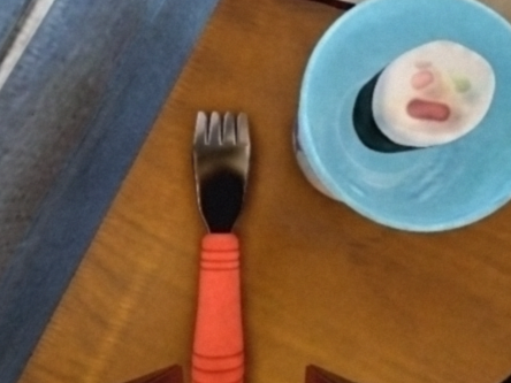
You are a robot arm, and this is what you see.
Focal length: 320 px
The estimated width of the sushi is 0.028 m.
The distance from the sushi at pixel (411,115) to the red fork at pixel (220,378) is 0.128 m.
